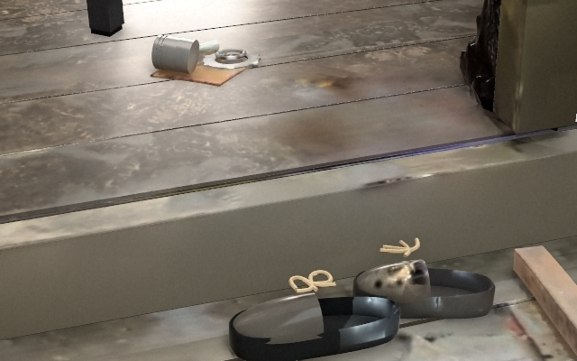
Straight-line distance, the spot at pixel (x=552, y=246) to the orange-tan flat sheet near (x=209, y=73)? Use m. 0.70
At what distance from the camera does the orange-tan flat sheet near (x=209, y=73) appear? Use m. 2.22
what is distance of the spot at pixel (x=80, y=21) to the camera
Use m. 2.45
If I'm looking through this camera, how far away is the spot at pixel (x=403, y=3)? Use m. 2.51
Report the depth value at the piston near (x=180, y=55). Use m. 2.17
